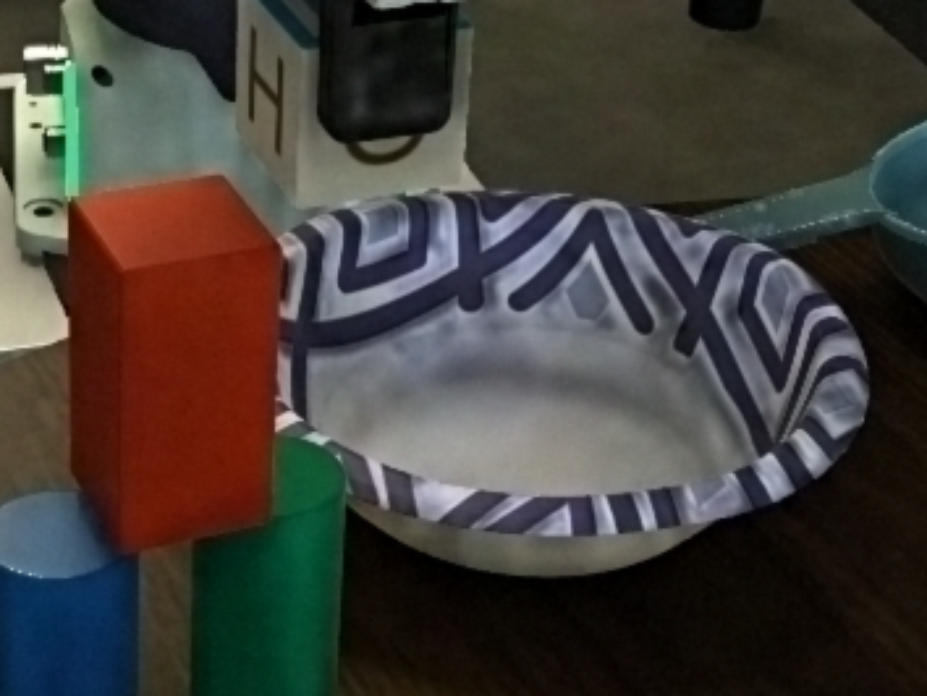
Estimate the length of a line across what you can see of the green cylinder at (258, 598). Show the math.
Physical size ≈ 2.9 cm
Edge pixels: (191, 595), (340, 602)
Size in pixels = √((340 - 191)² + (602 - 595)²) = 149 px
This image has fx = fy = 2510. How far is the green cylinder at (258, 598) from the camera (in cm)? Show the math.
Depth = focal length · physical size / size in pixels = 2510 · 2.9 / 149 = 48.9 cm
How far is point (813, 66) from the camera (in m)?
1.43
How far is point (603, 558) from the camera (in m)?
0.55
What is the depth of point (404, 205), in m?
0.63
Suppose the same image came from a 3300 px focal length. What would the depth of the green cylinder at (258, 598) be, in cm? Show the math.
Depth = focal length · physical size / size in pixels = 3300 · 2.9 / 149 = 64.2 cm
